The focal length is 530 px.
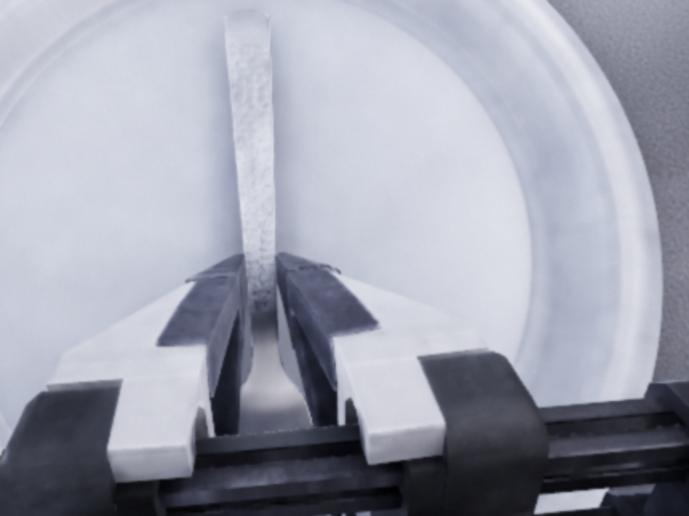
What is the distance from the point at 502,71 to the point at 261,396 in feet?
0.457

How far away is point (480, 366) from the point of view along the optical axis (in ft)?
0.289

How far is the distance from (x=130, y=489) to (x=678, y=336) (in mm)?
187

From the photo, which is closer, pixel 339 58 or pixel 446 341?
pixel 446 341

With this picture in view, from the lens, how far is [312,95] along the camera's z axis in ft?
0.627

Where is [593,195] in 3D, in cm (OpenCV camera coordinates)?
(8.0, -2.1, 18.2)

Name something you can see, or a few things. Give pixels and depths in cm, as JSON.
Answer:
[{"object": "silver fork", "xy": [286, 409], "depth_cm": 16.0}]

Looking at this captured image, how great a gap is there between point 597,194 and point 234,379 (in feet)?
0.427

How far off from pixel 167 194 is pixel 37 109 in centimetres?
5.8

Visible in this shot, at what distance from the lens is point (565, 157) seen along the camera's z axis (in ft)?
0.616

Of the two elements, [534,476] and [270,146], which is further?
[270,146]

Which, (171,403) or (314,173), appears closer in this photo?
(171,403)

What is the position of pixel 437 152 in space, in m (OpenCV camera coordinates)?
(0.032, -0.038, 0.194)

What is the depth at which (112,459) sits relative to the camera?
7.1 centimetres

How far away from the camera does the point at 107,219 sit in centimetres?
17.6

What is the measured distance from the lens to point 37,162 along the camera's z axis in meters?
0.175

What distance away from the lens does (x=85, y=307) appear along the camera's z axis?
0.171m

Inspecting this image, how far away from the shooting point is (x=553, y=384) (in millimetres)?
179
